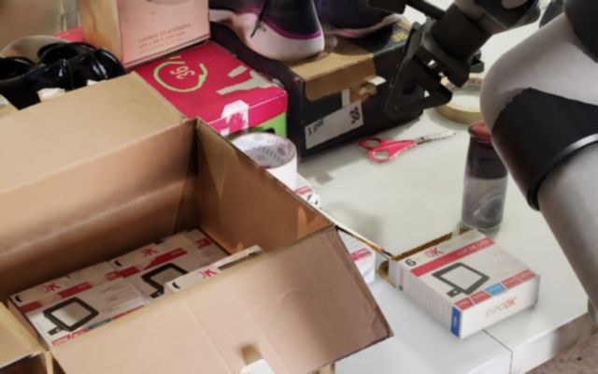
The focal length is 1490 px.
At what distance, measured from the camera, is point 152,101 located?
58.72 inches

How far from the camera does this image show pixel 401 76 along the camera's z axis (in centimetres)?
162.2

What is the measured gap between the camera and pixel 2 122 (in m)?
1.453

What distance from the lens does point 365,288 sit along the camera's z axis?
1.291 metres

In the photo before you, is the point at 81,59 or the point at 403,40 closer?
the point at 81,59

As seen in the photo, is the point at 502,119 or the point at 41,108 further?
the point at 41,108

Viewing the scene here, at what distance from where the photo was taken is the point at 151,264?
146.7 centimetres

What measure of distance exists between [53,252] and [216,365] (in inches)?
11.67

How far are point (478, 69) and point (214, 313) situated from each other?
0.812 meters

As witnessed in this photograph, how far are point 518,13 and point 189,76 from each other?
0.405 m

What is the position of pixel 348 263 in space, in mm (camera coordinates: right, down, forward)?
(44, 67, 1300)

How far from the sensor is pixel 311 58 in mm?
1748

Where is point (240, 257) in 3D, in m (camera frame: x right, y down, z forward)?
(-0.056, 0.067, 1.412)

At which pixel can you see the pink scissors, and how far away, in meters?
(393, 148), 1.789 meters

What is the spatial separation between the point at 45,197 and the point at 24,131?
0.266ft

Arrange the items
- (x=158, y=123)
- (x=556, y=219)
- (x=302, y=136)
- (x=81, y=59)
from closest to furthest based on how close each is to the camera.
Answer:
(x=556, y=219) < (x=158, y=123) < (x=81, y=59) < (x=302, y=136)

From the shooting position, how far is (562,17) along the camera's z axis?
1031 mm

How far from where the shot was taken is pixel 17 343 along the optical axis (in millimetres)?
1192

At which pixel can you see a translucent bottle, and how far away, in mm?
(491, 204), 1632 mm
